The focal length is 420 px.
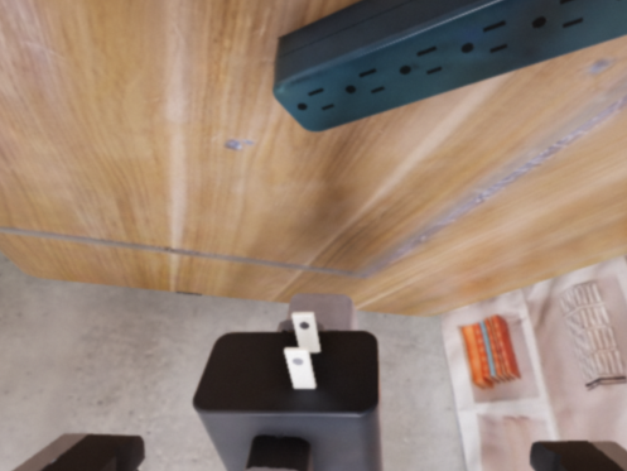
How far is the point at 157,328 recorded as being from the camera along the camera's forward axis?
0.714m

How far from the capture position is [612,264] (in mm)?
525

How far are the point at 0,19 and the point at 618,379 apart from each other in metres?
0.670

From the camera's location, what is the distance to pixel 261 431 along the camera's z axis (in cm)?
11.7

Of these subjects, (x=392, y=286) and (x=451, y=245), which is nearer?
(x=451, y=245)

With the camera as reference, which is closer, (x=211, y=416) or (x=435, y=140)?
(x=211, y=416)

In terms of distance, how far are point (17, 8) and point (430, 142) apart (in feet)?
0.834

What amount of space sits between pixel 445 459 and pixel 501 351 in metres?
0.261

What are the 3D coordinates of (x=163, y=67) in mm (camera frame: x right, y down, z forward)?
(-87, -98, 248)

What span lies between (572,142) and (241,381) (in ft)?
0.962

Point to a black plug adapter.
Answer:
[322, 369]

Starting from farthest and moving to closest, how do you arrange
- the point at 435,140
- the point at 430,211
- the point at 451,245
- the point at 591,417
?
the point at 591,417 → the point at 451,245 → the point at 430,211 → the point at 435,140

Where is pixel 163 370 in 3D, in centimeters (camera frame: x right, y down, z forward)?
(-24.8, 22.4, 69.5)

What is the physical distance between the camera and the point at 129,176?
14.51 inches

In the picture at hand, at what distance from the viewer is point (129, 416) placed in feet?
2.164

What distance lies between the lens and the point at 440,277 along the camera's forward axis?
0.609m

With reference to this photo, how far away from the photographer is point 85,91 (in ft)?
0.889

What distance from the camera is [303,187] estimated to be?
1.228 feet
